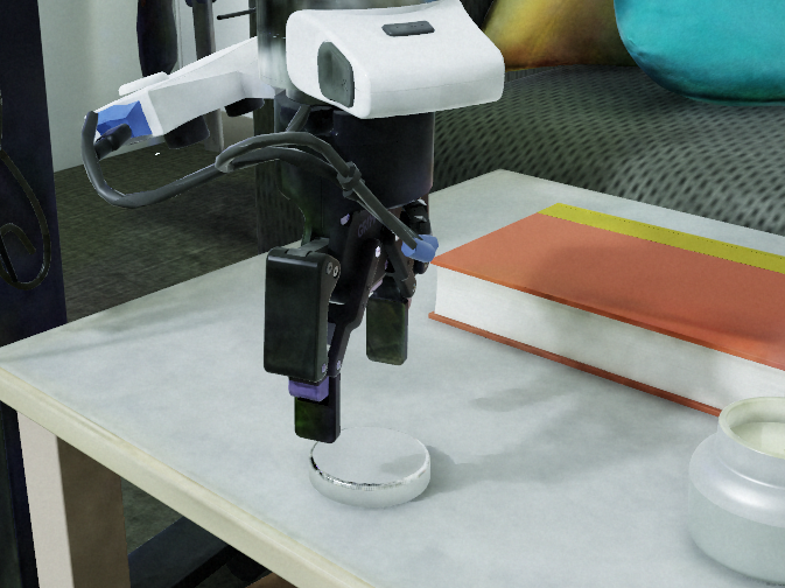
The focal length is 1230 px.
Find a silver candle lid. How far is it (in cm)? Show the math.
Pixel: (364, 481)
Opposite edges: (309, 467), (430, 467)
Size in the image = 430 − 309 = 121 px
Real size ≈ 6.2 cm
Distance = focal length × real size ÷ size in the image = 1230 × 6.2 ÷ 121 = 63.0 cm
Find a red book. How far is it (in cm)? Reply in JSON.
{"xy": [668, 282], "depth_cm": 76.1}
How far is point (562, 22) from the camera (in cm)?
150.2
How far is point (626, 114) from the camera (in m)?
1.307
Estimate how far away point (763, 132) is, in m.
1.228
